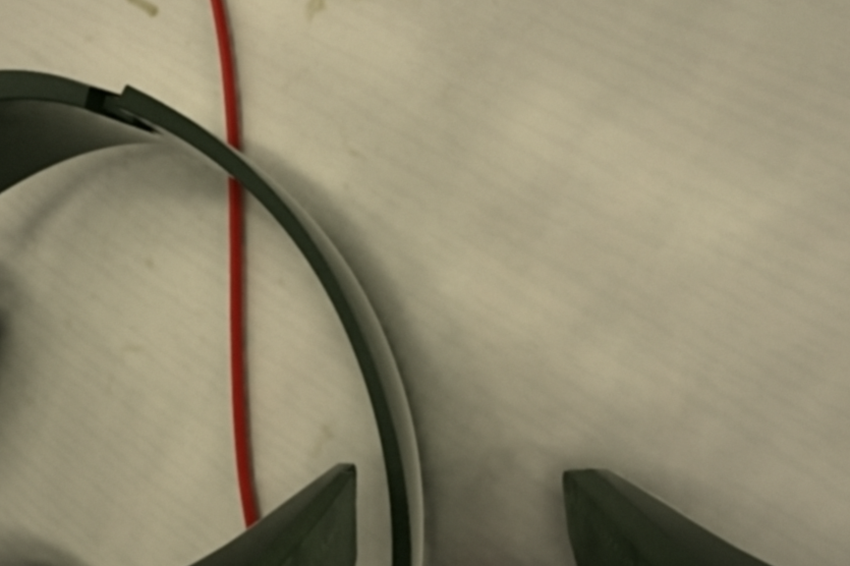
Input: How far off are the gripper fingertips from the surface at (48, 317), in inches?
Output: 5.2 inches
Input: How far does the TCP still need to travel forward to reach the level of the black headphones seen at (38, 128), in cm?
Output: 0.6 centimetres
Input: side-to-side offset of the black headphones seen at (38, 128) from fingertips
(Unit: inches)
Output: 3.6 inches left
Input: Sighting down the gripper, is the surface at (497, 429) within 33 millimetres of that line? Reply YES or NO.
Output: YES
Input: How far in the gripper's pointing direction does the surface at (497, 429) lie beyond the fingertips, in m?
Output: 0.019 metres
